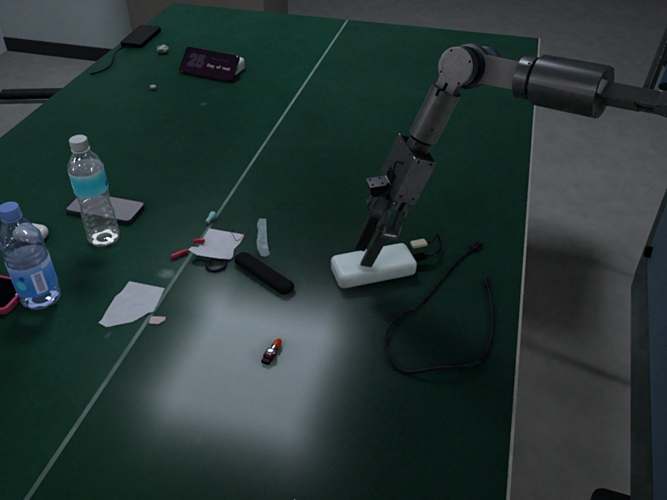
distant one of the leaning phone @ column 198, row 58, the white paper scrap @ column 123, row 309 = The leaning phone.
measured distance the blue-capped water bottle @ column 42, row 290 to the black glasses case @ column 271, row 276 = 387 millimeters.
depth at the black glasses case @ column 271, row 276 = 1209 millimeters.
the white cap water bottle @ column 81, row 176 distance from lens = 1194 millimeters.
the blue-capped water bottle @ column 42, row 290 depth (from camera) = 1138 millimeters.
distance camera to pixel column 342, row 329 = 1131 millimeters.
